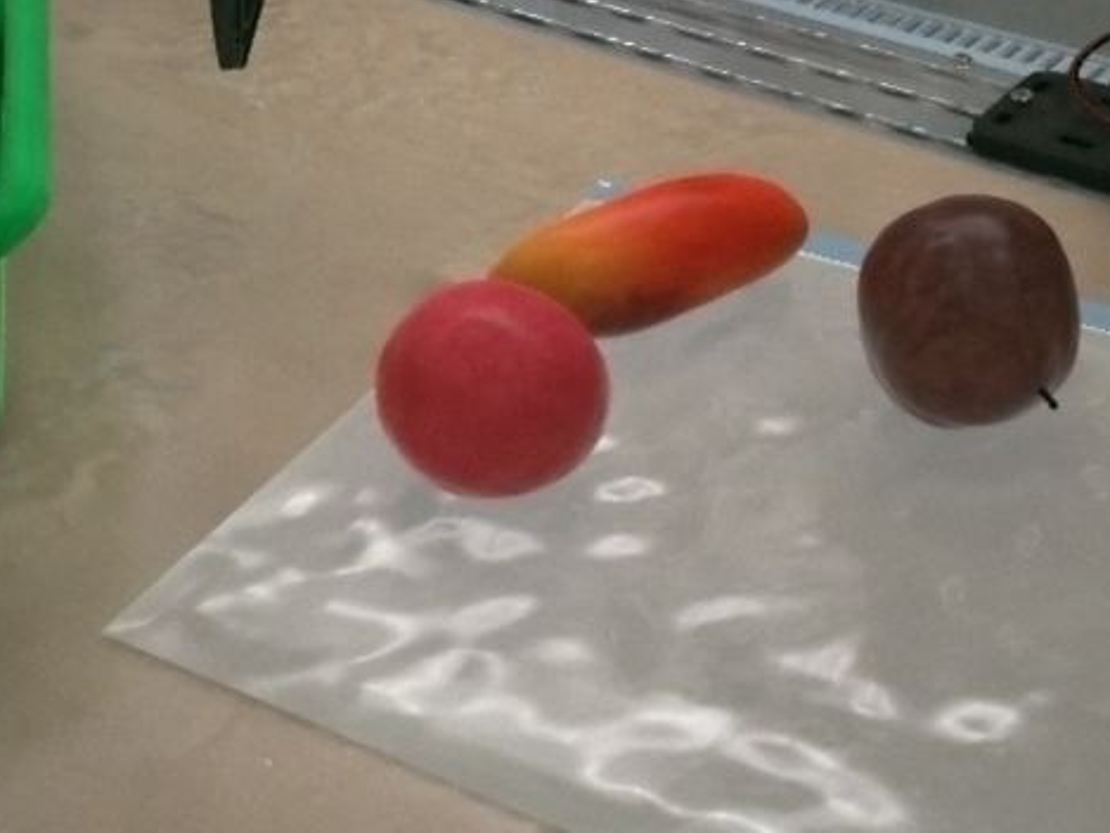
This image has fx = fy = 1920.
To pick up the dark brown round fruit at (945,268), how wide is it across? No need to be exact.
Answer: The estimated width of the dark brown round fruit at (945,268) is 7 centimetres.
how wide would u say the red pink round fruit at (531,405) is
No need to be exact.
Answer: The width across the red pink round fruit at (531,405) works out to 7 centimetres.
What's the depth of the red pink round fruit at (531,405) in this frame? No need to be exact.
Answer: The depth of the red pink round fruit at (531,405) is 58 centimetres.
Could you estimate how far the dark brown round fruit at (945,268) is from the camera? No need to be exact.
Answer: The dark brown round fruit at (945,268) has a depth from the camera of 61 centimetres.
